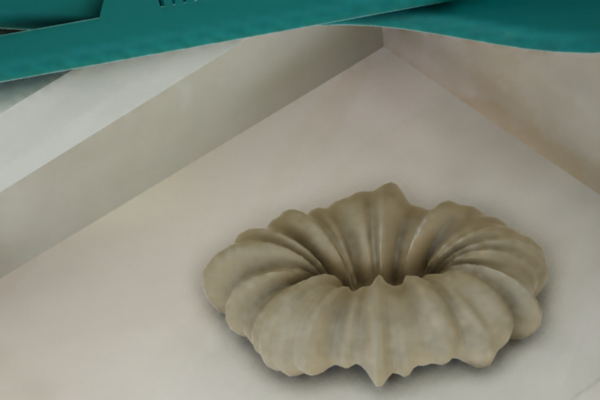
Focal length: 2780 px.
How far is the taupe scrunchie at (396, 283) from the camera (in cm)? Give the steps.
Physical size ~ 7.1 cm
Opposite edges: (225, 314), (544, 254)
Apparent size = sqrt((544 - 225)**2 + (314 - 254)**2) = 325 px
Distance from the camera = focal length * physical size / apparent size = 2780 * 7.1 / 325 = 60.7 cm
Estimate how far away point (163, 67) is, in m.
0.448
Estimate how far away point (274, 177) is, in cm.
65.8
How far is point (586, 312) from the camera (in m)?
0.616
